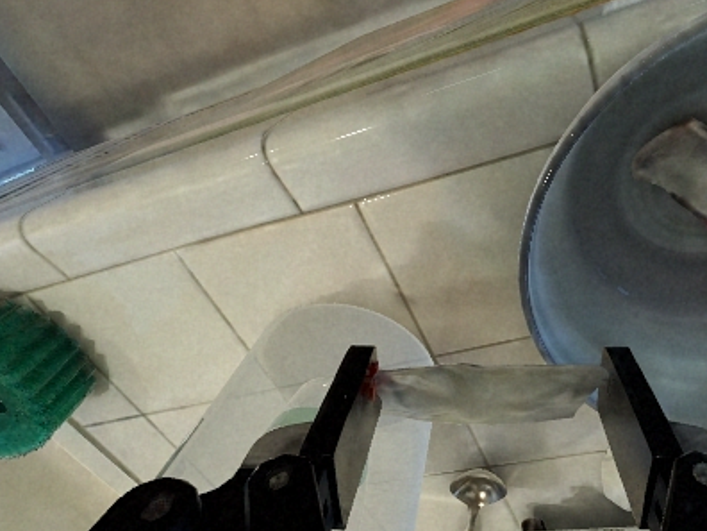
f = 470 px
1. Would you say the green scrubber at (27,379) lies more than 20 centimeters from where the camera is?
Yes.
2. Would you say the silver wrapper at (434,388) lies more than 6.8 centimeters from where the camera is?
Yes.
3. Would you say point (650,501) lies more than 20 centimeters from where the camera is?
No.
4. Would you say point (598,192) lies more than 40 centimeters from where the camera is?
No.
